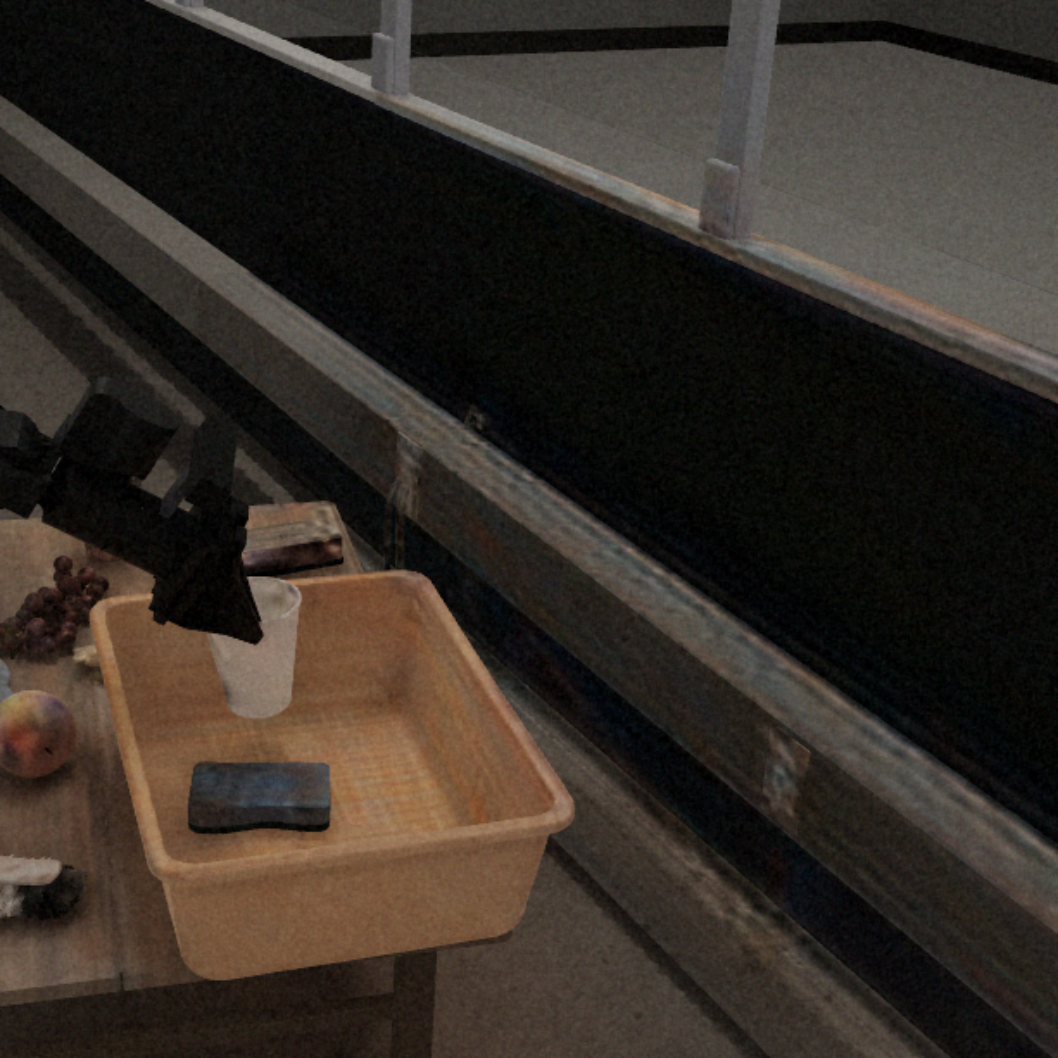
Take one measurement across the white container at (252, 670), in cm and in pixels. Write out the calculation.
Physical span ≈ 7.2 cm
Opposite edges: (209, 642), (294, 651)
Apparent span = √((294 - 209)² + (651 - 642)²) = 85 px
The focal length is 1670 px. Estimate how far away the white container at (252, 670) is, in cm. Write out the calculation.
Depth = focal length × physical span / apparent span = 1670 × 7.2 / 85 = 141.5 cm
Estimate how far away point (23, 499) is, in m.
1.235
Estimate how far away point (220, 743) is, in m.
1.473
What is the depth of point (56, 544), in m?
1.811
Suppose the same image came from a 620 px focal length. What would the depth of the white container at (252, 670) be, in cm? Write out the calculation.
Depth = focal length × physical span / apparent span = 620 × 7.2 / 85 = 52.5 cm
